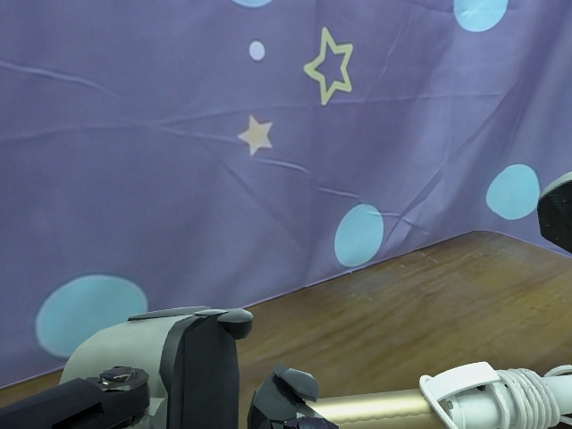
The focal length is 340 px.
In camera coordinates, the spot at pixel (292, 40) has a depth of three hundred eleven millimetres.
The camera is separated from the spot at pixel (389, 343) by three hundred thirty millimetres.
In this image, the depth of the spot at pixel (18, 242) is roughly two hundred fifty-three millimetres.
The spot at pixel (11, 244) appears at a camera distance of two hundred fifty-one millimetres.
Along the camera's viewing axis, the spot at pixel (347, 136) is three hundred eighty millimetres out.
